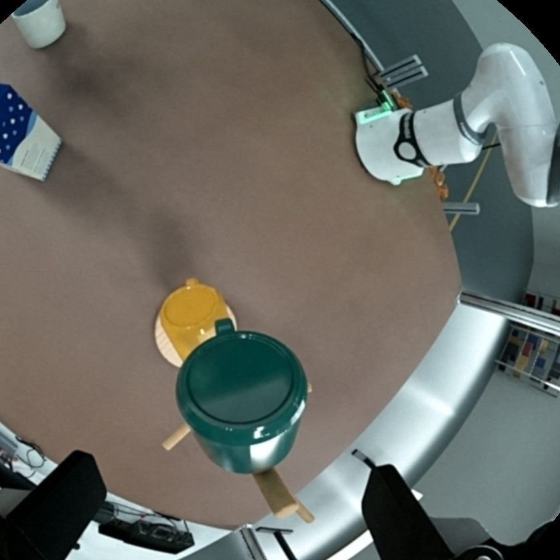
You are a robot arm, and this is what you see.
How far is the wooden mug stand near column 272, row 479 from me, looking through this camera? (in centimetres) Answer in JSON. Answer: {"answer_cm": 12.9}
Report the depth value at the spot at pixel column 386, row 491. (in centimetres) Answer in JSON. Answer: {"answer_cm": 4.6}
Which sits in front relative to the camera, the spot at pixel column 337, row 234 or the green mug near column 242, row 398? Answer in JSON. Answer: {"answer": "green mug near column 242, row 398"}
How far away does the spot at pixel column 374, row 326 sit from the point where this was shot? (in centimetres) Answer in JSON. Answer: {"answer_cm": 60.0}
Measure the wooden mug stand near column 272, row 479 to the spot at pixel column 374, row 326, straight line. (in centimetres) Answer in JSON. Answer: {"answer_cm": 52.7}
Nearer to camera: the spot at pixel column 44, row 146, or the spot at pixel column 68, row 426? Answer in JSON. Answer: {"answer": "spot at pixel column 44, row 146"}
